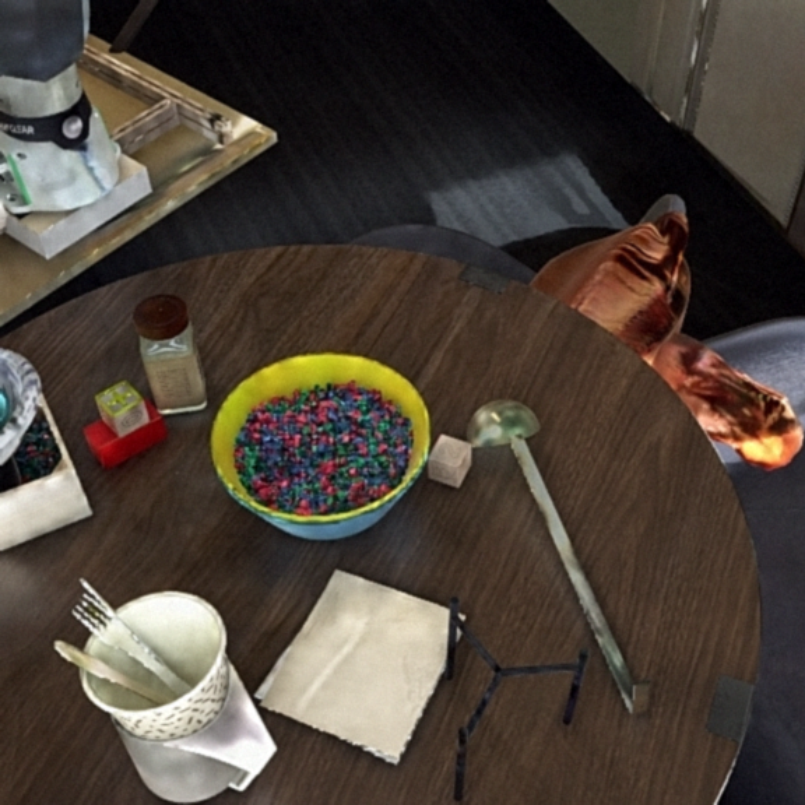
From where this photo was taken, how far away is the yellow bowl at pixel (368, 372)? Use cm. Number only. 96.2
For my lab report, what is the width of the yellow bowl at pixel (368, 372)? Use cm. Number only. 17.6
